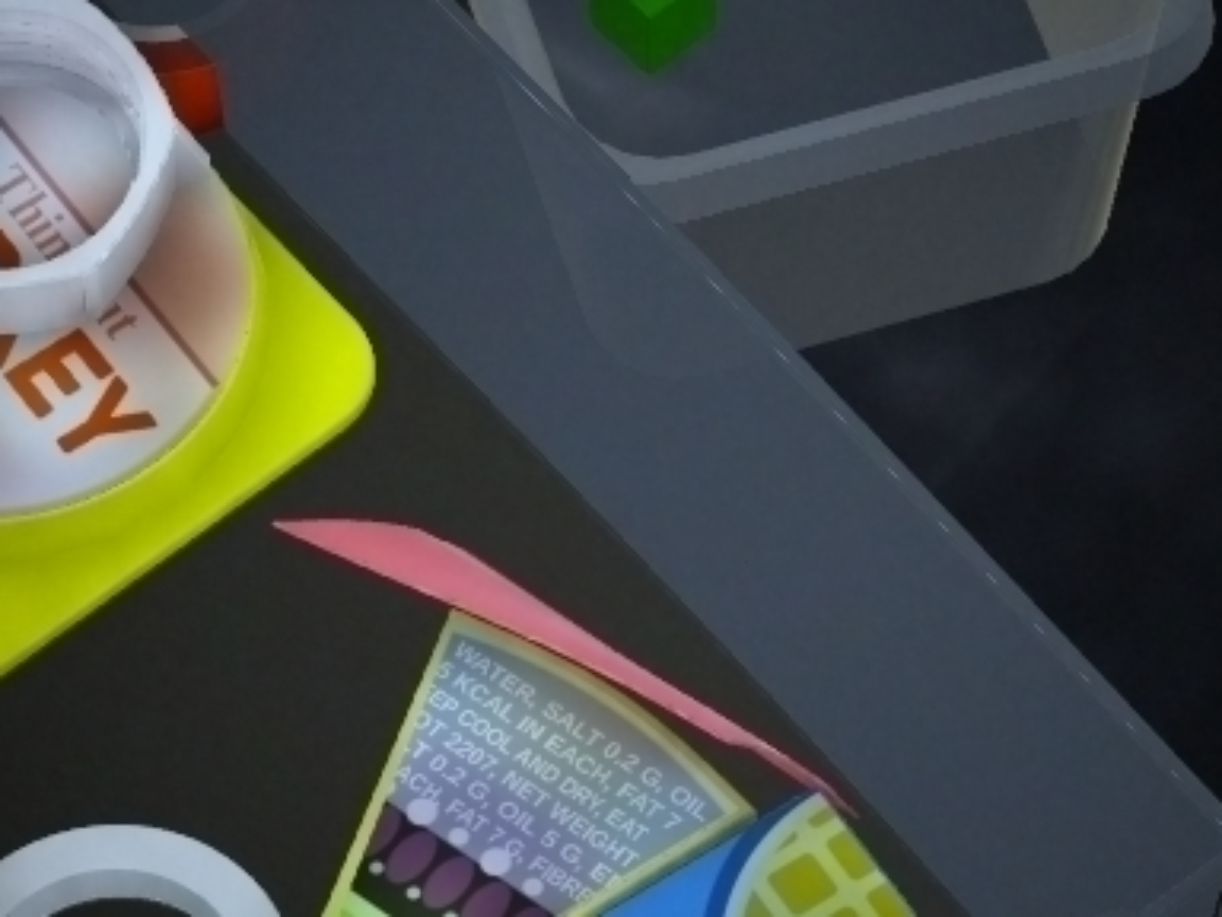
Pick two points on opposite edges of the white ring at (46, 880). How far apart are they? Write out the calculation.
True size ≈ 1.1 cm
Opposite edges: (112, 825), (112, 897)
Size in pixels = 897 - 825 = 72 px
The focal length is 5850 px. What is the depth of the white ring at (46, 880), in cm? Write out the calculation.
Depth = focal length · true size / size in pixels = 5850 · 1.1 / 72 = 89.4 cm
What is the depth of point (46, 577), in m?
0.913
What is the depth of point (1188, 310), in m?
1.965
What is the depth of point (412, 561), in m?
0.864
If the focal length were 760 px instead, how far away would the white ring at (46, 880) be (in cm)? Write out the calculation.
Depth = focal length · true size / size in pixels = 760 · 1.1 / 72 = 11.6 cm
